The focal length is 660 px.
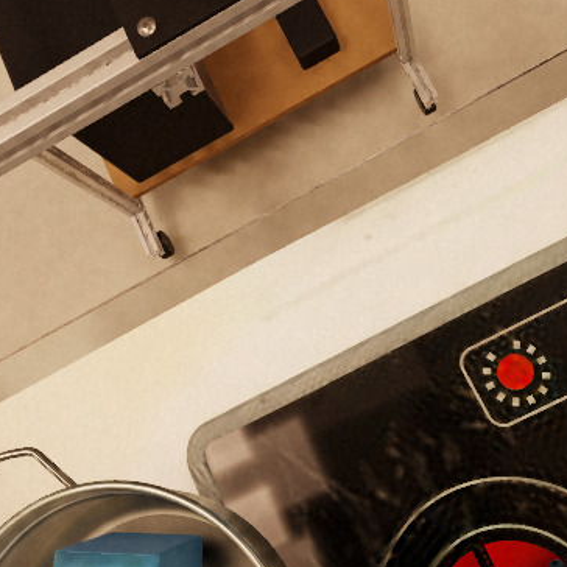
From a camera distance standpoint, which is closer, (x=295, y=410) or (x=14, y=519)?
(x=14, y=519)

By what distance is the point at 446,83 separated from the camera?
3.177ft

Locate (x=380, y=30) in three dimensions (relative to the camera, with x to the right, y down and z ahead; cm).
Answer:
(13.5, -34.3, 91.7)

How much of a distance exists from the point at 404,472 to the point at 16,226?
40.60 inches

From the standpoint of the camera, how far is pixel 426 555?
0.21m

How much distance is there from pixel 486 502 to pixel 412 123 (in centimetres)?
82.7

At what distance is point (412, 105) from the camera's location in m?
0.98

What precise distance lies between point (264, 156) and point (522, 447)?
0.86 m

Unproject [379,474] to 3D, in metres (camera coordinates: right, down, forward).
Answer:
(0.033, 0.066, 0.223)

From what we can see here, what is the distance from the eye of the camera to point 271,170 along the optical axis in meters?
1.02

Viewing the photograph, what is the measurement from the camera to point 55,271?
1087mm

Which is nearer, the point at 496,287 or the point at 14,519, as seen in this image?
the point at 14,519

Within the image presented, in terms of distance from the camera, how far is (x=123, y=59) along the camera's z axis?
0.995 ft

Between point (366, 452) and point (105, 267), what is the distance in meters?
0.90

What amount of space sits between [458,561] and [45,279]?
3.229ft

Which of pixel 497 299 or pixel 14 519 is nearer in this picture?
pixel 14 519

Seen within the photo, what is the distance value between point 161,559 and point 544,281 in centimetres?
15.0

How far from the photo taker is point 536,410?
213mm

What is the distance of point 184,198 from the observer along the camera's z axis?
1.05 meters

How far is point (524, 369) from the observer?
0.701ft

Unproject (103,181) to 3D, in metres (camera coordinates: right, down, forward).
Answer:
(-0.231, -0.131, 0.894)
